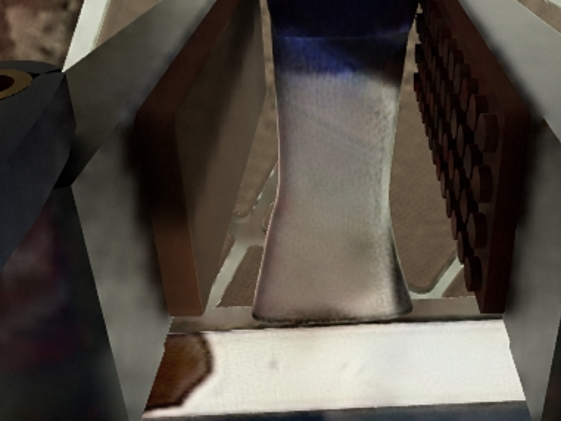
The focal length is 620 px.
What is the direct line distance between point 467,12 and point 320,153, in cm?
Around 4.0 centimetres, point to point.

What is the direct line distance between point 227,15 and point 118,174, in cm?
Around 3.3 centimetres, point to point.

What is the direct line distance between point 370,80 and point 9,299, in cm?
Around 6.5 centimetres, point to point.

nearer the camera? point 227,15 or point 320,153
The closer one is point 227,15.

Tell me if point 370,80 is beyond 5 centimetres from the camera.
yes

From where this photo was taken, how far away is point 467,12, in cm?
Depth: 6.7 centimetres.

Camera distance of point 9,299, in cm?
It's roughly 4.2 centimetres from the lens.

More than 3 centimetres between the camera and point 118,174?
yes

